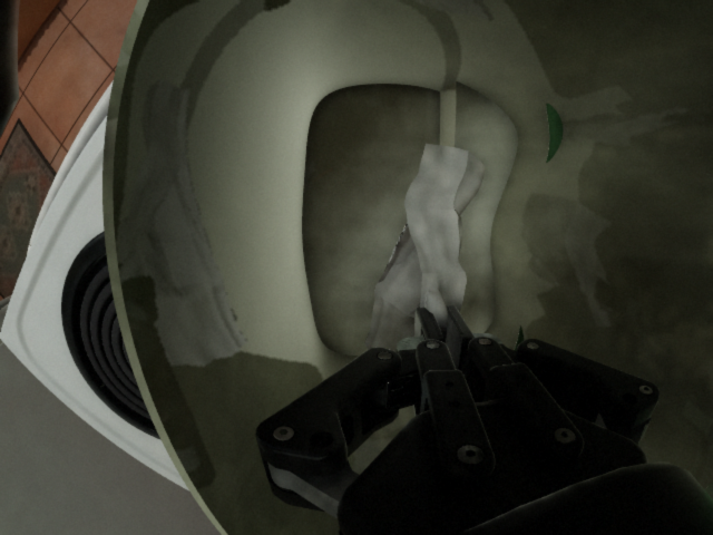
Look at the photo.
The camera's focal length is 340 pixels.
Compute the depth of the spot at pixel column 543, row 90 in camera coordinates. A rough figure will do.
approximately 14 centimetres

Guess how far the spot at pixel column 544, row 422 is from the lens. A rough figure will do.
approximately 7 centimetres

Tell me if the spot at pixel column 662, row 122 is nearer to the camera than 20 centimetres. Answer yes or no.
yes

The spot at pixel column 712, row 358 and the spot at pixel column 156, row 395: which one is nearer to the camera?
the spot at pixel column 156, row 395

